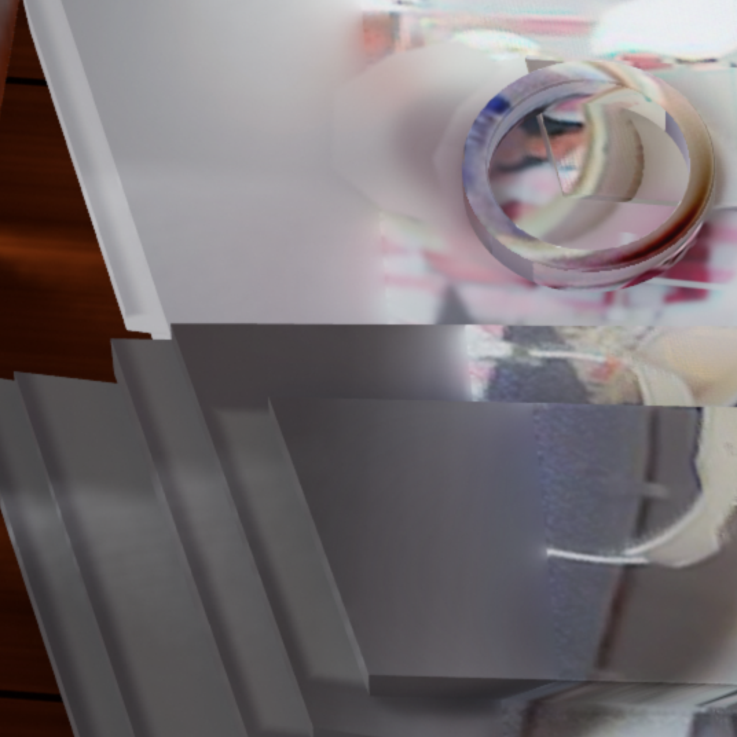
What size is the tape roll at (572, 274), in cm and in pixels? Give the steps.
Real size ~ 8.9 cm
Edge pixels: (462, 176), (715, 176)
Size in the image = 715 - 462 = 253 px
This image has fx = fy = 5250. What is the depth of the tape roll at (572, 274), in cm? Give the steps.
Depth = focal length * real size / size in the image = 5250 * 8.9 / 253 = 184.7 cm
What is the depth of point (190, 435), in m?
1.806
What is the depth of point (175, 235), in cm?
185.8
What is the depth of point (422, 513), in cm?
175.9
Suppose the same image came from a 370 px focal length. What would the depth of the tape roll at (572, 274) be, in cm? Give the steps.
Depth = focal length * real size / size in the image = 370 * 8.9 / 253 = 13.0 cm
